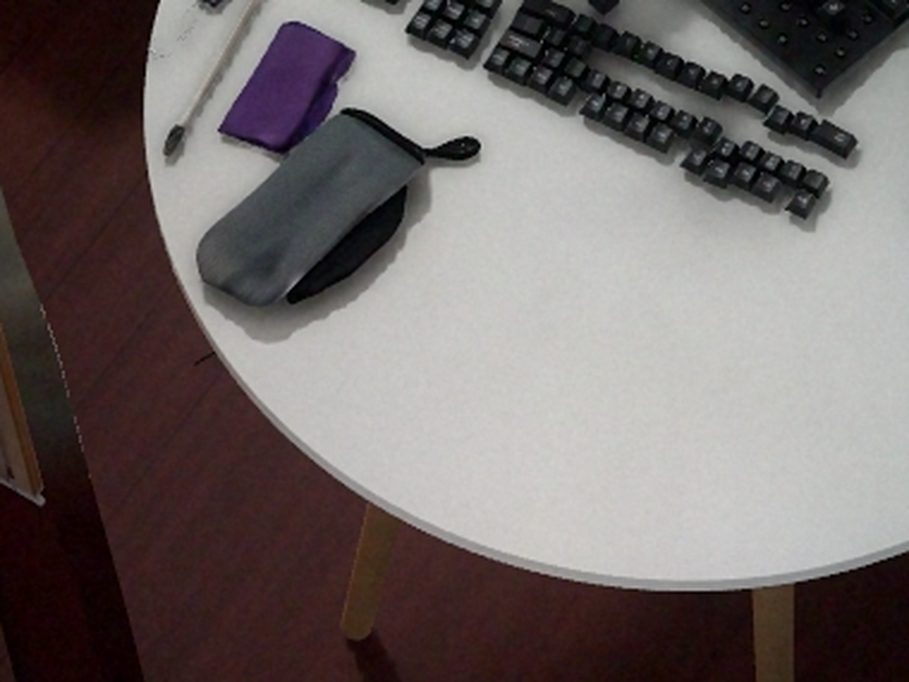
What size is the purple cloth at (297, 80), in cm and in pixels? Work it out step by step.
Real size: about 10.1 cm
Edges: (258, 145), (325, 36)
Size in the image = sqrt((325 - 258)^2 + (145 - 36)^2) = 128 px
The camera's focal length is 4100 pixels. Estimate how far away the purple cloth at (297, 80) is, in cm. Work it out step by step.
Distance = focal length * real size / size in the image = 4100 * 10.1 / 128 = 323.5 cm
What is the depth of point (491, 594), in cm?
369.3
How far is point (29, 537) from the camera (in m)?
3.281
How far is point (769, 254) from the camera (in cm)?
299.9
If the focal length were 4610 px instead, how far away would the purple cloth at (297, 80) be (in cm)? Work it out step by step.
Distance = focal length * real size / size in the image = 4610 * 10.1 / 128 = 363.8 cm
